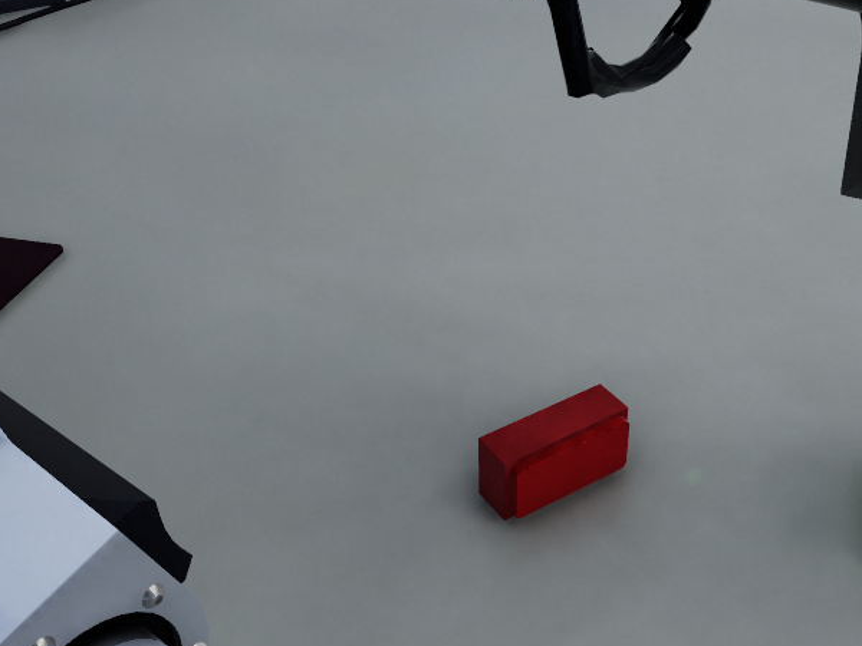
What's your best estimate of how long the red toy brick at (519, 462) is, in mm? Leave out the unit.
69
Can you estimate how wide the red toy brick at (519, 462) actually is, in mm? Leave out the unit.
37
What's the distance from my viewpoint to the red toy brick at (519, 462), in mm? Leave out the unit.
447
